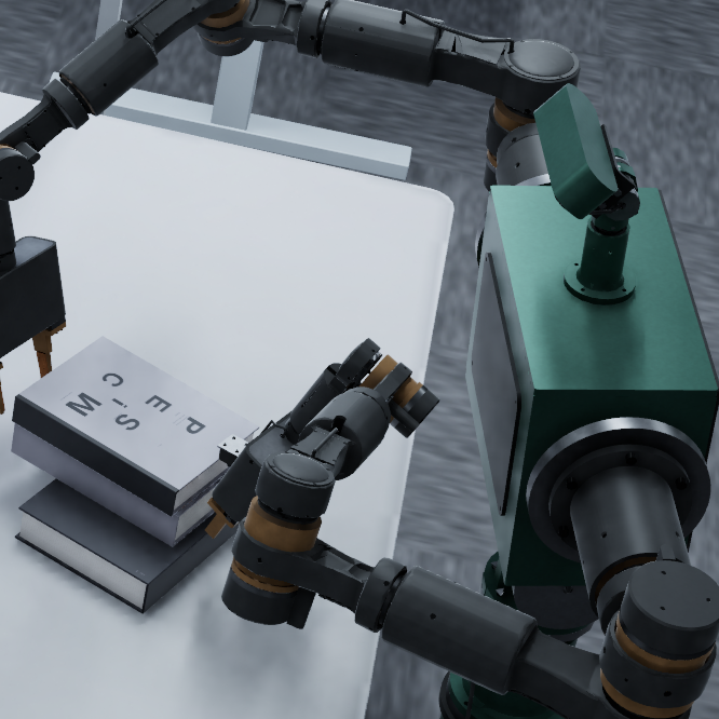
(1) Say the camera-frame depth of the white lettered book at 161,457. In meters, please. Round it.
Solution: 2.9
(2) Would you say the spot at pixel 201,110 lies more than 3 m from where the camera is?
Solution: yes
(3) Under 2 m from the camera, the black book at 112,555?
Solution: no
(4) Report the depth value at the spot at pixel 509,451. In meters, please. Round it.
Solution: 2.5
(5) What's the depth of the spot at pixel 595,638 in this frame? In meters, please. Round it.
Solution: 4.0
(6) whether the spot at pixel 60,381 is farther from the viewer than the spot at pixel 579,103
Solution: yes
